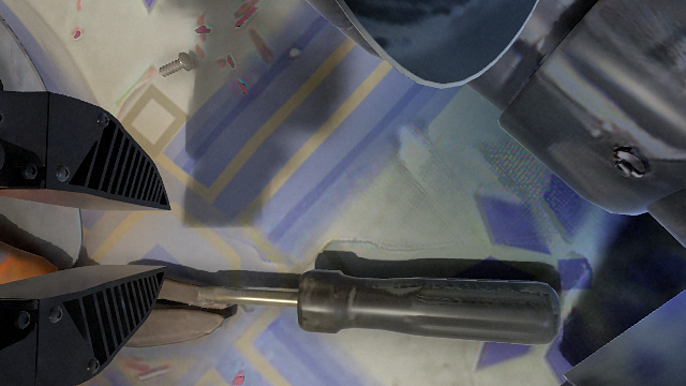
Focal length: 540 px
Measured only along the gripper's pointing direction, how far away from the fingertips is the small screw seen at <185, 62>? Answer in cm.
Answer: It's 4.1 centimeters.
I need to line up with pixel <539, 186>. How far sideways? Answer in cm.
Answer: For pixel <539, 186>: 14.2 centimeters to the right.
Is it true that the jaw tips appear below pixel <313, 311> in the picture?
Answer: No.
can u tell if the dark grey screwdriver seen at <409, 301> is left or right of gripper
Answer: Right.
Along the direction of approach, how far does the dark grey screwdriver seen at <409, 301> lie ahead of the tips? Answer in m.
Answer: Around 0.026 meters forward.
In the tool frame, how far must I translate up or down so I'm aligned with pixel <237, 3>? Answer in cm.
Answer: In the end effector's frame, the vertical correction needed to align with pixel <237, 3> is 9.9 centimeters up.
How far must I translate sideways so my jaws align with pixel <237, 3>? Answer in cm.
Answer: Roughly 1.9 centimeters to the right for pixel <237, 3>.
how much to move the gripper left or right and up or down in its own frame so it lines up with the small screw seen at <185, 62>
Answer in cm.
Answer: Go 0.1 centimeters to the left and 7.2 centimeters up.
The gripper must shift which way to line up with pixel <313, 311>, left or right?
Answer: Right.
